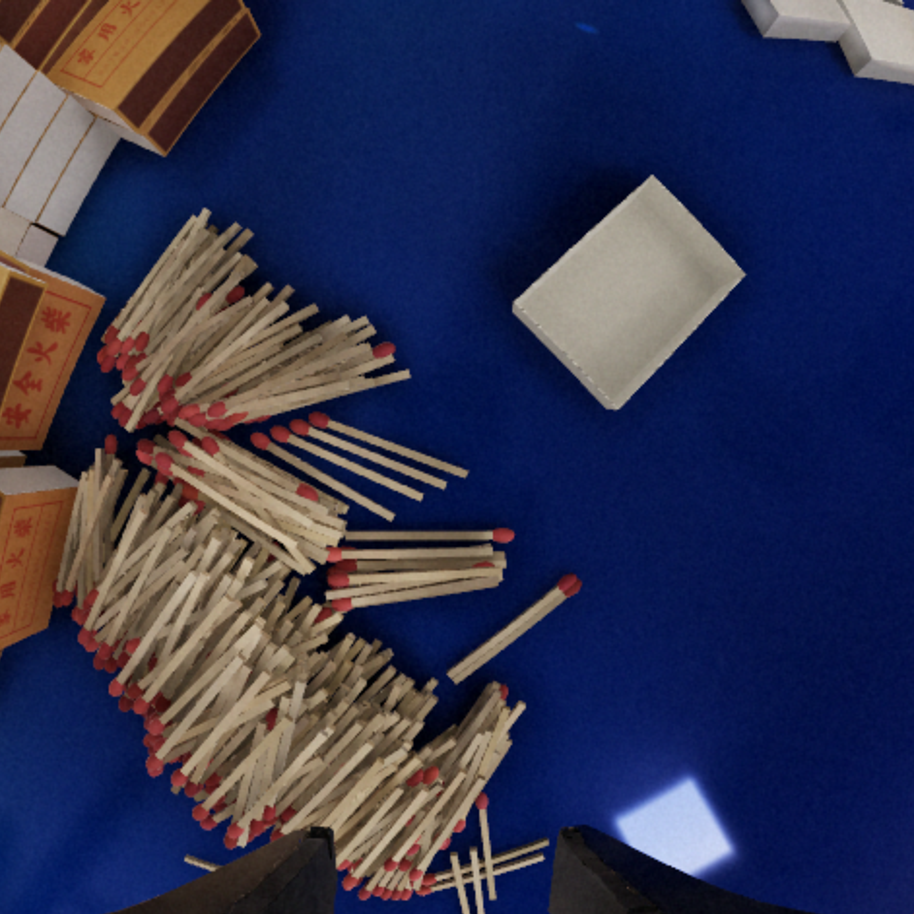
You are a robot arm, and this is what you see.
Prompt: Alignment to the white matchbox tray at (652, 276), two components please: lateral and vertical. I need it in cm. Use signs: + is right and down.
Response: 5.5, -10.1

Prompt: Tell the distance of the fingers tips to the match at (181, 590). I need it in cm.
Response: 8.1

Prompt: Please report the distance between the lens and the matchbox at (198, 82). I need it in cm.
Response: 13.0

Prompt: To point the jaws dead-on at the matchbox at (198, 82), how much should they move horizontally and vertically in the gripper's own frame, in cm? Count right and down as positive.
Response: -7.1, -16.2

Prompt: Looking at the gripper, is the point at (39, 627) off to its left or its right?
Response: left

